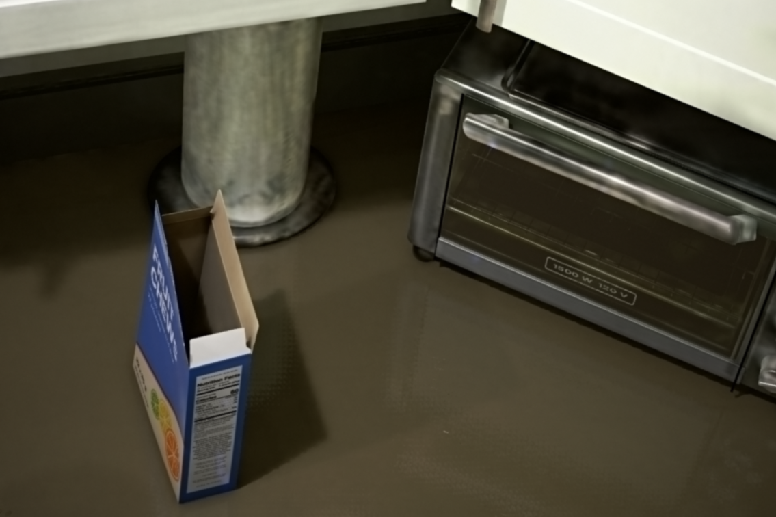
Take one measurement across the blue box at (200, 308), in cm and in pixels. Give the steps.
Real span ≈ 29.2 cm
Opposite edges: (175, 494), (216, 193)
Apparent span = √((216 − 175)² + (494 − 193)²) = 304 px
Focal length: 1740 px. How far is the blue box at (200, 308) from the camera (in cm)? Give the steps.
Distance = focal length × real span ÷ apparent span = 1740 × 29.2 ÷ 304 = 167.1 cm
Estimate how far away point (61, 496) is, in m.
1.646
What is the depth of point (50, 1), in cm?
138.1
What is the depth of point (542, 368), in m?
1.820
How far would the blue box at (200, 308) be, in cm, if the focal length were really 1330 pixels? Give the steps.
Distance = focal length × real span ÷ apparent span = 1330 × 29.2 ÷ 304 = 127.8 cm
